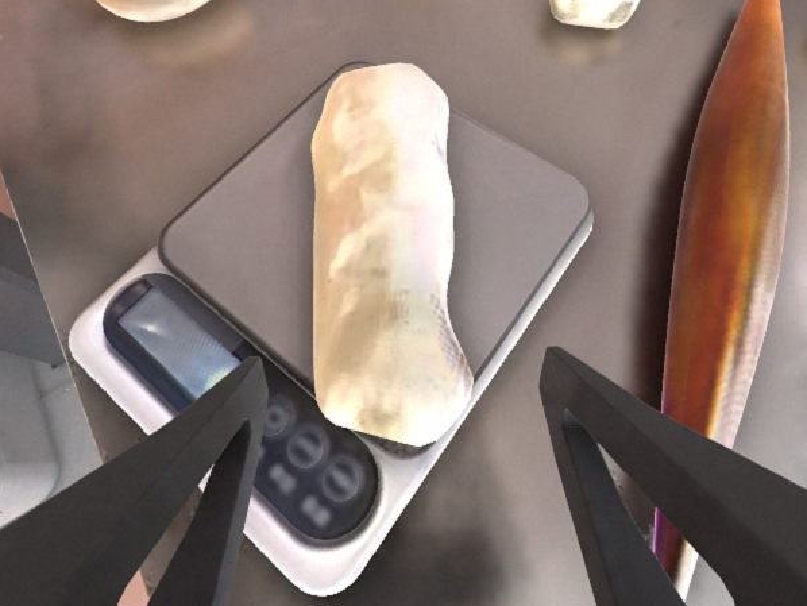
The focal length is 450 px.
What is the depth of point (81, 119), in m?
0.23
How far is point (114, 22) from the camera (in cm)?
26.2
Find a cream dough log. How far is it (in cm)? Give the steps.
Position in the image: (383, 116)
Endpoints: (375, 66), (397, 441)
Apparent span = √((397 − 375)² + (441 − 66)²) = 376 px
Actual span ≈ 13.0 cm
Distance from the camera = focal length × actual span ÷ apparent span = 450 × 13.0 ÷ 376 = 15.6 cm
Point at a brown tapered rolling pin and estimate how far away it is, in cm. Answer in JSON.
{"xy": [738, 104], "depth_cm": 19.4}
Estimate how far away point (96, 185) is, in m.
0.22
